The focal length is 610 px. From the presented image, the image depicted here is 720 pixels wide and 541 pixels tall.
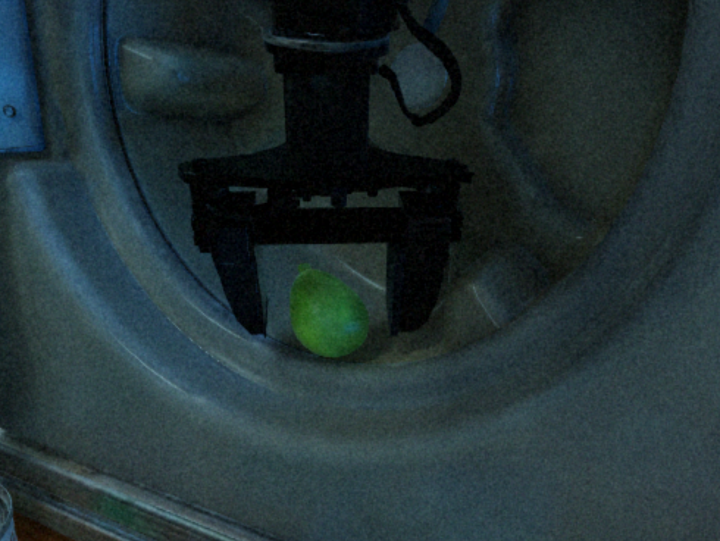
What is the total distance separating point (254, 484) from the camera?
229mm

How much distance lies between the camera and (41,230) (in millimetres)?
265

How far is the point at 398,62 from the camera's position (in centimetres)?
28.9

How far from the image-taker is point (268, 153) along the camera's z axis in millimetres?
231

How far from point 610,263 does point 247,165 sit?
125mm

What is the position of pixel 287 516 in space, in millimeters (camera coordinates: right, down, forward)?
(-27, 94, 224)

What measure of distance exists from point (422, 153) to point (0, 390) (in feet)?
0.78

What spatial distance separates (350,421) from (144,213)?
0.452 feet

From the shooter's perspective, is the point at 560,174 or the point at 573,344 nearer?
the point at 573,344

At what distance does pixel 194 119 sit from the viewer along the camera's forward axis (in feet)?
1.06

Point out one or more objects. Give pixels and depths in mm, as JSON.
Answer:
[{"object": "lime-green toy", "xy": [313, 300], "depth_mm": 239}]

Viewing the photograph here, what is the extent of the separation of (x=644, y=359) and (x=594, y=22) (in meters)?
0.17

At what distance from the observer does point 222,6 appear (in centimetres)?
32.6

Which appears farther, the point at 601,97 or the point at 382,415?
the point at 601,97

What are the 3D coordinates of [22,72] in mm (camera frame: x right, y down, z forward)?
(-137, -79, 263)

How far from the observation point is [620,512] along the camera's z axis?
159mm

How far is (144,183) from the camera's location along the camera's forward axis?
0.29 meters

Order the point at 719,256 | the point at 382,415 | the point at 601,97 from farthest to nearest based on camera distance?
the point at 601,97
the point at 382,415
the point at 719,256
